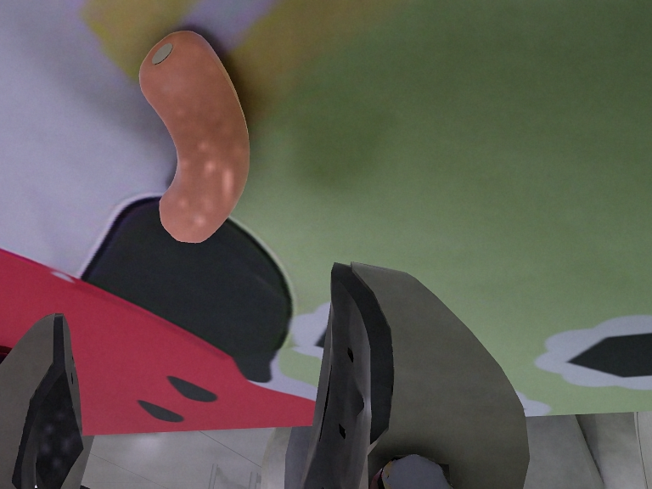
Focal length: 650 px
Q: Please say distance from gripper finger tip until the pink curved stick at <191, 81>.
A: around 52 mm
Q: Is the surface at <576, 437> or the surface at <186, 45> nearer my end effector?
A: the surface at <186, 45>
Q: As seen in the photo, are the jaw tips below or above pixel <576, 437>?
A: above
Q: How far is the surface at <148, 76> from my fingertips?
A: around 55 mm
